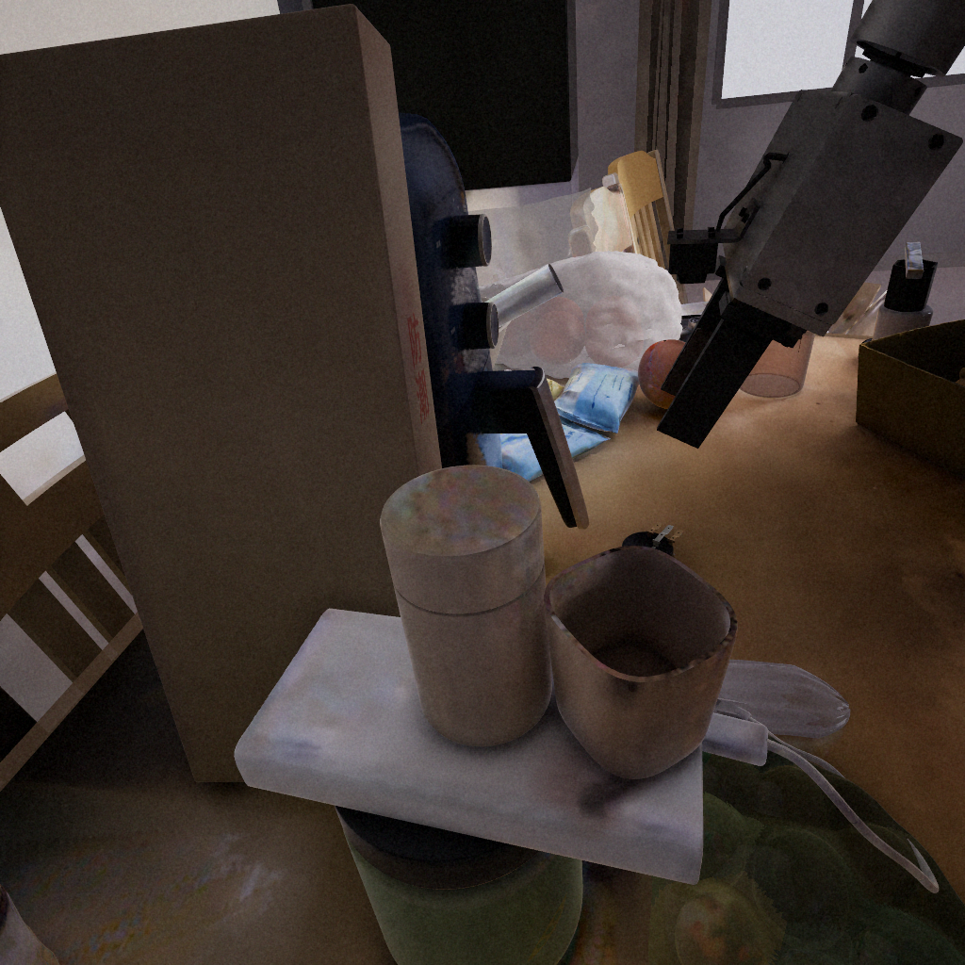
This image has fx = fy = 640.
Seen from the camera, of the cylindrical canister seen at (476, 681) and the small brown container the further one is the small brown container.
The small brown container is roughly 5.4cm across.
